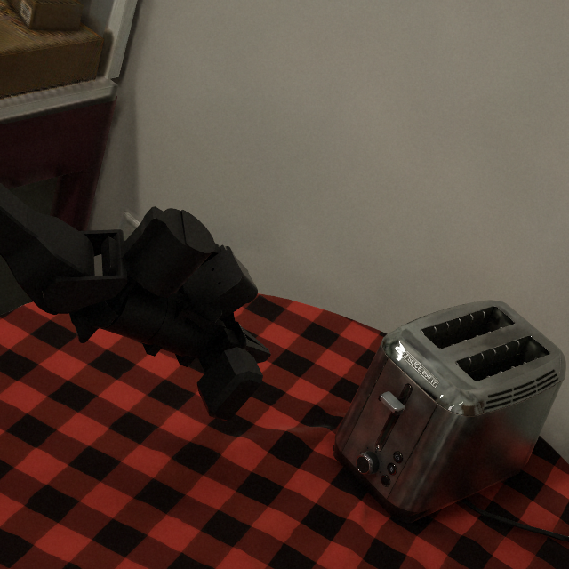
the silver toaster @ (430, 417) depth from viewpoint ... 146 centimetres
camera depth of point (194, 287) ... 126 centimetres
point (345, 552) range from camera ... 146 centimetres
